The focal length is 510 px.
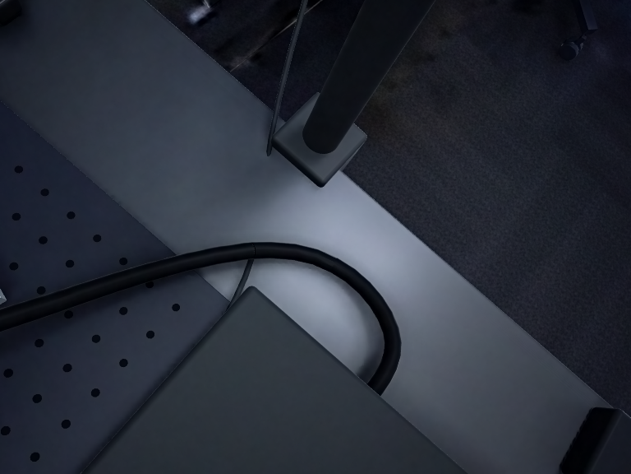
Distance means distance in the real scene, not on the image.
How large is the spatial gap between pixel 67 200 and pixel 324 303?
208mm

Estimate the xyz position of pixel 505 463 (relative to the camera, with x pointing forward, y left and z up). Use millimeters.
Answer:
(404, -151, -179)

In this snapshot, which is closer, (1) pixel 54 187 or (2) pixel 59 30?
(1) pixel 54 187

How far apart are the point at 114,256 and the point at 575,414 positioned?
1.287ft

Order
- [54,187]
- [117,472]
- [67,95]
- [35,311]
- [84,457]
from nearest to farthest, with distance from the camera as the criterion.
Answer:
[117,472]
[35,311]
[84,457]
[54,187]
[67,95]

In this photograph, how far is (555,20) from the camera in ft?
5.141

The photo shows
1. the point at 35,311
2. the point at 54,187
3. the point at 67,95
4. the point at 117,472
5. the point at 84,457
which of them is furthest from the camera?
the point at 67,95

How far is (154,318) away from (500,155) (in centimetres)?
123.4

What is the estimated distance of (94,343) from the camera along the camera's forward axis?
0.352 meters

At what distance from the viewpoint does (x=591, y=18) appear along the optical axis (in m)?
1.437

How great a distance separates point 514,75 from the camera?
147.4cm

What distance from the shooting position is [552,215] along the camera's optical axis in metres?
1.384

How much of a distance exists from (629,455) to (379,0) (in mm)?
381

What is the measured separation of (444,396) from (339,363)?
0.142m

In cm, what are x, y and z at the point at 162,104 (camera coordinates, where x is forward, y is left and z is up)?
(42.0, 12.7, 10.9)

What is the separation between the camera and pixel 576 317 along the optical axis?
1.322 meters

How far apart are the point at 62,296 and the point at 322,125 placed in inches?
8.41

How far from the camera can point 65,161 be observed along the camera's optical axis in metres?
0.379

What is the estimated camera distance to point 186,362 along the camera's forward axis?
0.949 ft

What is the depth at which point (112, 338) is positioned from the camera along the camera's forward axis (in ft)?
1.164

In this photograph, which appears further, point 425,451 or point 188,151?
point 188,151

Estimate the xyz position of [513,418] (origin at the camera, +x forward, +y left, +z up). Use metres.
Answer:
(0.415, -0.162, -0.148)

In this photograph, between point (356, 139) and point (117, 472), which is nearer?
point (117, 472)
